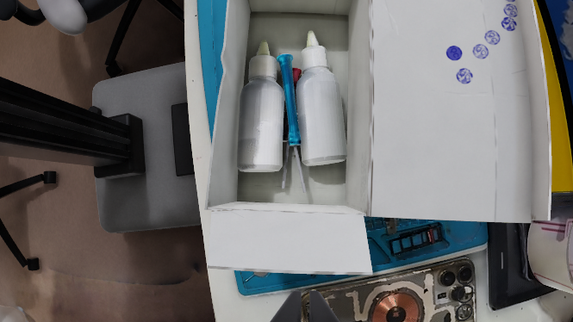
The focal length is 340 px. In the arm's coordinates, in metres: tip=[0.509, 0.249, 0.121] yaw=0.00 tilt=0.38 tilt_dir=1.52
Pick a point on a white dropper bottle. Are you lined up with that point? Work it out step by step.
White dropper bottle: at (310, 95)
Spot straight below the gripper: (301, 236)
Gap right in the image ~ 0.004 m
Gap up in the image ~ 0.109 m
Image right, in the arm's axes = (cos(yaw), sin(yaw)) = (cos(0.00), sin(0.00)) = (1.000, 0.000)
Image up, in the arm's axes = (-sin(yaw), cos(yaw)) = (0.000, 1.000)
Move = gap right * image right + gap up * image up = 0.004 * (1.000, 0.000) + 0.109 * (0.000, 1.000) = (0.004, 0.109) m
Target = tip + move = (0.509, 0.249) + (0.004, 0.109) = (0.513, 0.358) m
Length of the move = sqrt(0.004**2 + 0.109**2) = 0.109 m
Lined up (within 0.02 m)? 0.109 >= 0.02, so no
